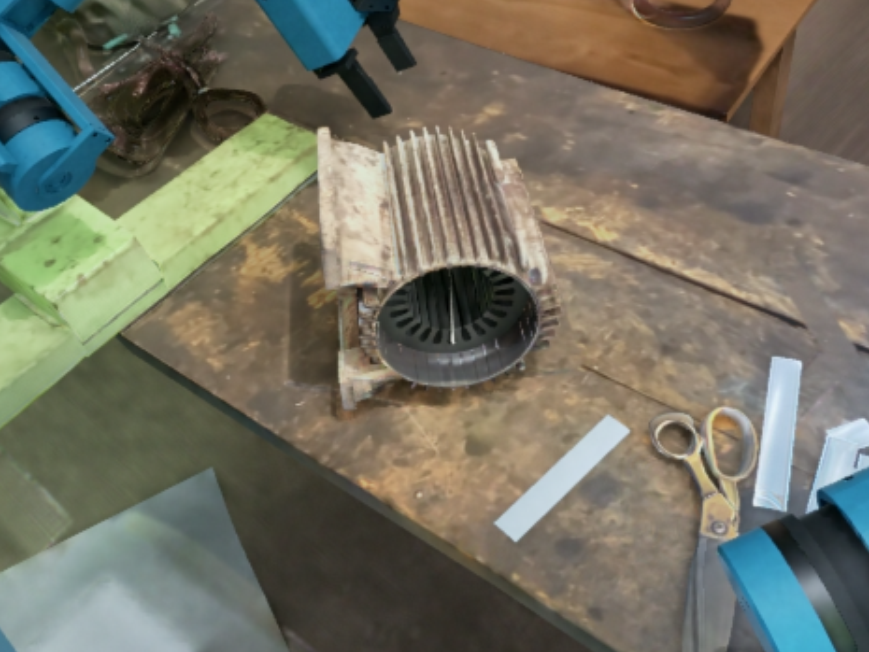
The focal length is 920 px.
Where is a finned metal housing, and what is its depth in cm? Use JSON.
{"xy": [369, 219], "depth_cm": 72.8}
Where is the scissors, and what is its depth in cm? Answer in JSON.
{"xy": [716, 514], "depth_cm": 68.1}
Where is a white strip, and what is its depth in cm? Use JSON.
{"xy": [782, 445], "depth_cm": 72.0}
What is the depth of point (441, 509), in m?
0.732
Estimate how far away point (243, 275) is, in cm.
94.5
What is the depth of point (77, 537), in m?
1.839
